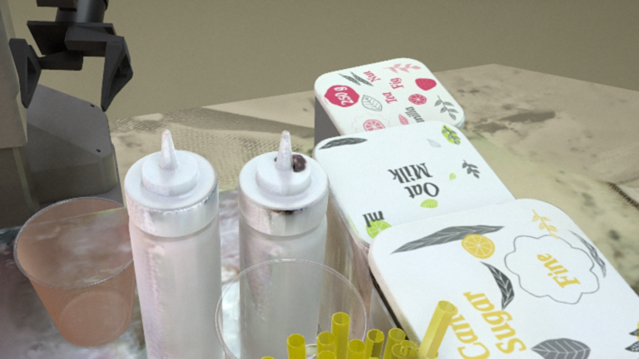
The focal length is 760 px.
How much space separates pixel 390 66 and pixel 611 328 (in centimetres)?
32.5

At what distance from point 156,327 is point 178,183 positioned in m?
0.13

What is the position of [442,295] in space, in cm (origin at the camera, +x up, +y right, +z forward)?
(-6.4, 6.8, 42.3)

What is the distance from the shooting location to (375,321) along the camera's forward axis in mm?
465

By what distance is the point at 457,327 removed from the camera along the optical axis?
40.6cm

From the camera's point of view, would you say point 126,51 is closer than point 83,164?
Yes

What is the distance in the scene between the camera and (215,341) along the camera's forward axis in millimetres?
577

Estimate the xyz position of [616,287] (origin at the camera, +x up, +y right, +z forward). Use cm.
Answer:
(-6.2, 17.1, 43.9)

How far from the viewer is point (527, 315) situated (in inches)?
16.43

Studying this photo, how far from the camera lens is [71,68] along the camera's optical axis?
0.96 metres

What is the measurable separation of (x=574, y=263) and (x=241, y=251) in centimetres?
21.5

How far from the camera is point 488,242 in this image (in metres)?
0.46

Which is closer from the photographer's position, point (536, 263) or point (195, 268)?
point (536, 263)

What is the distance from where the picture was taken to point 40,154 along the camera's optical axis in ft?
5.73

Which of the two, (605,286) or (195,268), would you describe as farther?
(195,268)

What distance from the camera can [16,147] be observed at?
5.014 ft

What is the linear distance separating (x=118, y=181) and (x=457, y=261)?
1.56 metres

